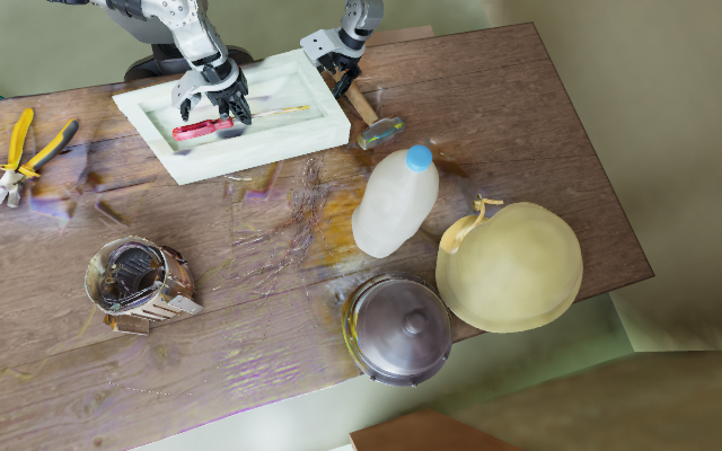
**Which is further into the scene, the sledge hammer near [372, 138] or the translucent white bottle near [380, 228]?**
the sledge hammer

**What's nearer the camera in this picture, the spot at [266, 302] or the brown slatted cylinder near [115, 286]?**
the brown slatted cylinder near [115, 286]

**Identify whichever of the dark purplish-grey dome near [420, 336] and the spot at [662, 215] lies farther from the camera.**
the spot at [662, 215]

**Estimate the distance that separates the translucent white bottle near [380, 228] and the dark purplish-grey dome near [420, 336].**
0.170 metres

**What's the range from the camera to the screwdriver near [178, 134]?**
0.699 metres

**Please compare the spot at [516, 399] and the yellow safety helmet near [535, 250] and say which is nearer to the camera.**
the yellow safety helmet near [535, 250]

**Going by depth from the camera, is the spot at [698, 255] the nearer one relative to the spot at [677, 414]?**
no

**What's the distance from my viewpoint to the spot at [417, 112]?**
0.890 metres

